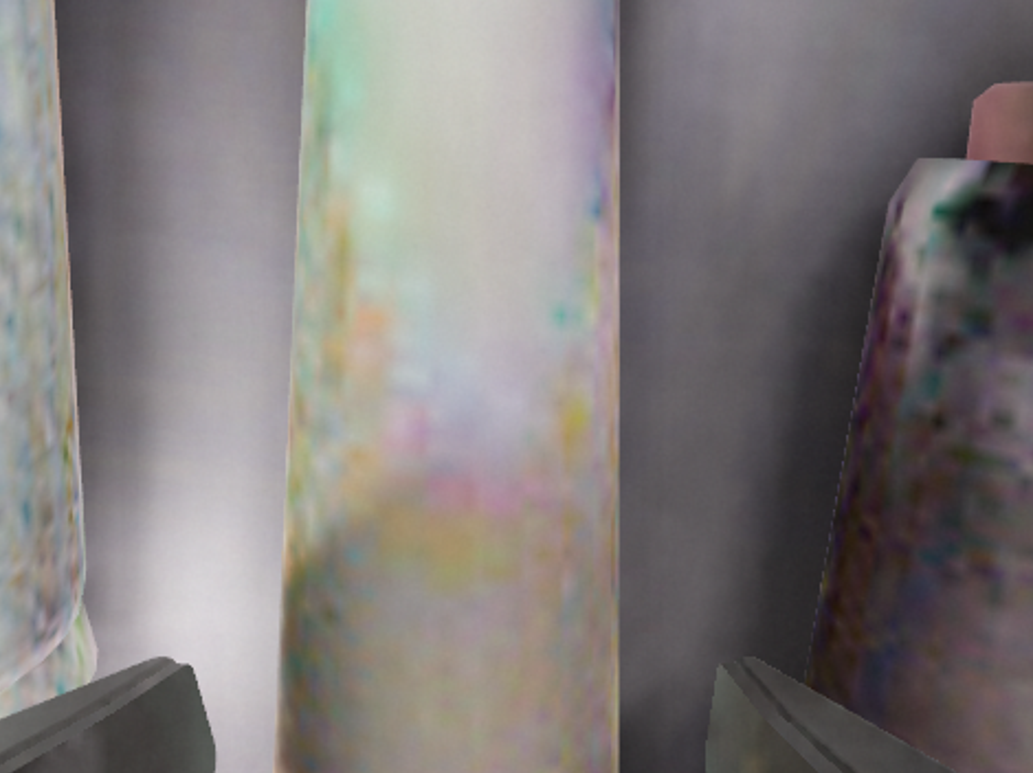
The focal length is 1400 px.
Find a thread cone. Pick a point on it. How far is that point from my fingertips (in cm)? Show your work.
Where the fingertips would meet: at (457, 702), depth: about 10.0 cm
Thread cone: at (429, 165), depth: about 8.6 cm
Ahead = object depth - fingertip depth = 8.6 - 10.0 = -1.4 cm
Right of the fingertips: about -0.1 cm
Down from the fingertips: about -3.5 cm
Distance = sqrt(ahead^2 + right^2 + down^2) = sqrt((-1.4)^2 + (-0.1)^2 + (-3.5)^2) = 3.8 cm
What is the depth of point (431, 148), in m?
0.085
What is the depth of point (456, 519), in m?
0.090
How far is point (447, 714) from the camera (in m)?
0.093
